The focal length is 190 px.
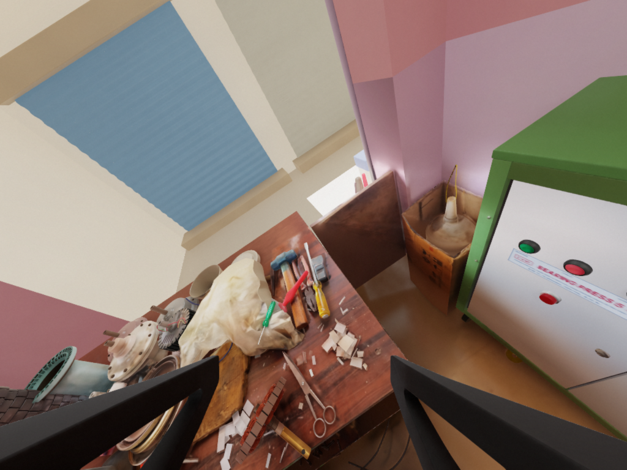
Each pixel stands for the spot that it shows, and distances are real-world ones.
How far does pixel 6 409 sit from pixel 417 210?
4.902ft

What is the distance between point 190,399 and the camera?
81 millimetres

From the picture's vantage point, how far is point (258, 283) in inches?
22.94

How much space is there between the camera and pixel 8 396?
0.492 metres

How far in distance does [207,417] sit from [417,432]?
60.5cm

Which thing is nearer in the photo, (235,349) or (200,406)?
(200,406)

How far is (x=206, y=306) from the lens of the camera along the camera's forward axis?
1.734ft

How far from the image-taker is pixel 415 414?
77mm

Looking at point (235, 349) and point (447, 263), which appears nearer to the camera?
point (235, 349)

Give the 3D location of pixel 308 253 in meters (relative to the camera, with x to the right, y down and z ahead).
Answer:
(-0.016, 0.065, 0.667)

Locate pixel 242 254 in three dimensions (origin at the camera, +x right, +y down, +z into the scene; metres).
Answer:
(-0.304, 0.085, 0.794)

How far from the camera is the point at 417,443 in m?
0.073

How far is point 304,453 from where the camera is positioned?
0.333m

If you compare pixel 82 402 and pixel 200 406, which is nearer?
pixel 82 402

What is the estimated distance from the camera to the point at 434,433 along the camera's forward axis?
71 millimetres

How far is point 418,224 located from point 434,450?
1069 millimetres

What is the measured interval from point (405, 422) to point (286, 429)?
401mm
